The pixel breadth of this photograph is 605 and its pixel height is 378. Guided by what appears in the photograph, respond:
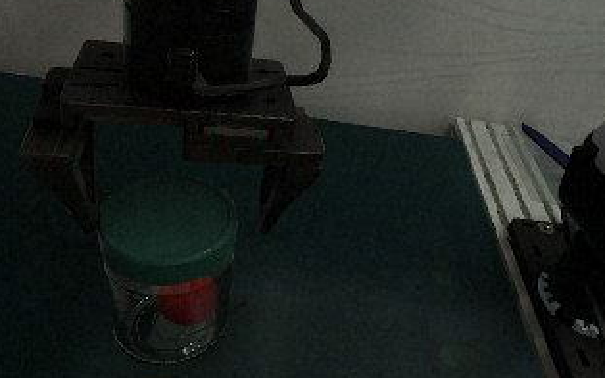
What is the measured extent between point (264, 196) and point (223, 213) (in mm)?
26

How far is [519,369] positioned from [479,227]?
155 mm

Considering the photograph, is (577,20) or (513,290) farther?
(577,20)

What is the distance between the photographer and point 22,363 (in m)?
0.337

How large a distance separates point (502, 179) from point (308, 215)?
24.6cm

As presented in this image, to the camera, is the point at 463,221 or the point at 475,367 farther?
the point at 463,221

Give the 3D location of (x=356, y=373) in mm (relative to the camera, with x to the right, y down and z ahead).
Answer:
(40, 128, 355)

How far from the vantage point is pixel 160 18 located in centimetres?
20.6

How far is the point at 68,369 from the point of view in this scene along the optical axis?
337 mm

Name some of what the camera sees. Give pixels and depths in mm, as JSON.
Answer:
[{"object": "clear container", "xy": [148, 329], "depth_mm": 308}]

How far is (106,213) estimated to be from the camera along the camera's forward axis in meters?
0.293

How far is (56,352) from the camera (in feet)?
1.133

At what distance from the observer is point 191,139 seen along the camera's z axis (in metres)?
0.235

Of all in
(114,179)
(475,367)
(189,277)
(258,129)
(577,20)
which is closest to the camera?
(258,129)

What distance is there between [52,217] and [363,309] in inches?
10.29

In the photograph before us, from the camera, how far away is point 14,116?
0.530 metres

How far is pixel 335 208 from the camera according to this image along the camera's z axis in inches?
19.09

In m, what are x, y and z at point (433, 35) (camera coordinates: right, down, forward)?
(0.161, -0.188, 0.592)
